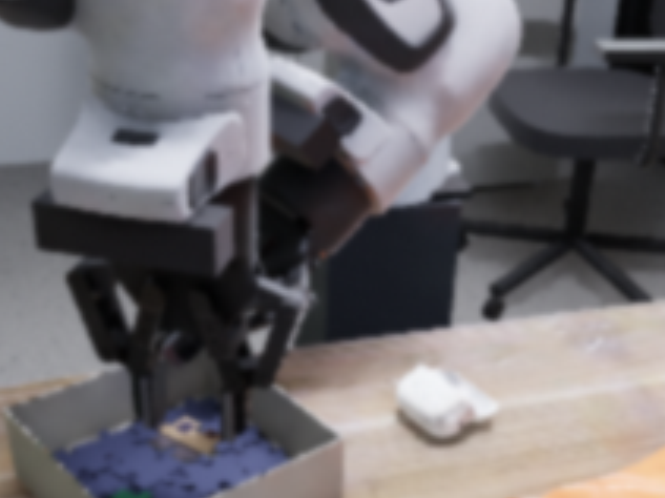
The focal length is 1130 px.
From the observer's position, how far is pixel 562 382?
844 mm

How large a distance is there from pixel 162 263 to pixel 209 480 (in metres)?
0.21

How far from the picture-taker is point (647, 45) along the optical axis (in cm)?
230.0

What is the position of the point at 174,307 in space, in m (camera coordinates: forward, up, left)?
(0.633, -0.033, 0.086)

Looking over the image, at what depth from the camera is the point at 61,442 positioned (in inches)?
29.35

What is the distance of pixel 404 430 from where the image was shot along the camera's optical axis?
78.5 cm

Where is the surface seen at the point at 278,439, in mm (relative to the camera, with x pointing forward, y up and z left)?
(752, -128, 35)

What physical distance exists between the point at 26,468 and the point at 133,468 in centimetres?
6.4

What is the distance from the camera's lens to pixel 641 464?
0.73 meters

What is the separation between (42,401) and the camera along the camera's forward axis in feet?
2.38

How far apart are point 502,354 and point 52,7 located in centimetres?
46.0

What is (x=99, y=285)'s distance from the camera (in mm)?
646

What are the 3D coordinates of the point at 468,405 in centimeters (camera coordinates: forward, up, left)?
(76.7, -10.8, -9.4)

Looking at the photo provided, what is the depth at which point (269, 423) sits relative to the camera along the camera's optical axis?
29.78 inches

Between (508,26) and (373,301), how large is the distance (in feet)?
1.38

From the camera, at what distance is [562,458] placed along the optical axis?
2.487ft
